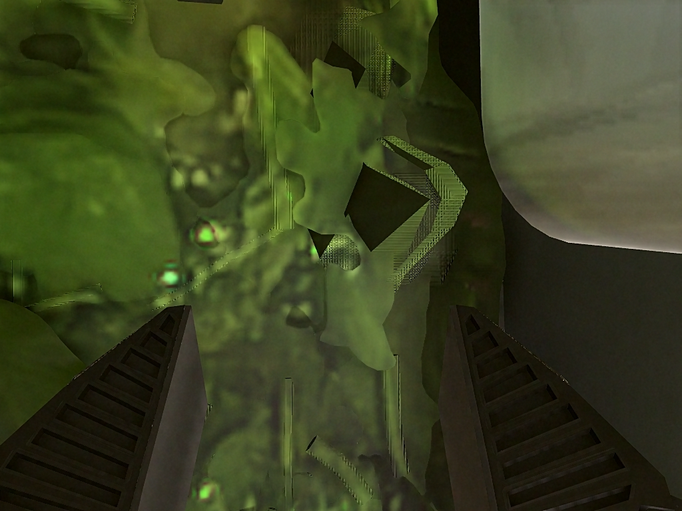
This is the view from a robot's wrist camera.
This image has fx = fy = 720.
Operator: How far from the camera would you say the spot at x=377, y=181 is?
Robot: Around 18.7 cm
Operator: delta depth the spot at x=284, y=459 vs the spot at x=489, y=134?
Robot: Around 12.9 cm
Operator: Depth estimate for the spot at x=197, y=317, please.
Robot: Around 23.0 cm
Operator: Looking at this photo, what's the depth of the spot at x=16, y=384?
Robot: Around 20.0 cm
